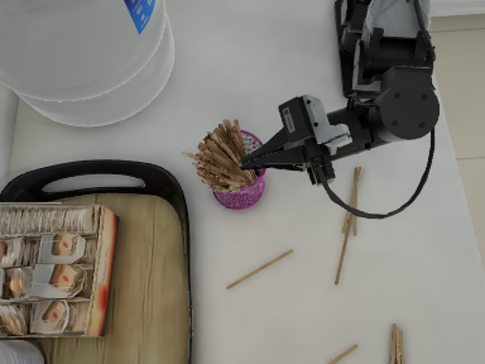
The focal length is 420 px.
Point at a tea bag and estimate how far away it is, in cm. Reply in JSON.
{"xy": [49, 248], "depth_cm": 53.7}
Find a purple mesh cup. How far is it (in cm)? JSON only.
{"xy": [235, 205], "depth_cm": 60.9}
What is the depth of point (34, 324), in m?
0.509
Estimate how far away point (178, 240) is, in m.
0.606
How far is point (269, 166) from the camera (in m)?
0.515
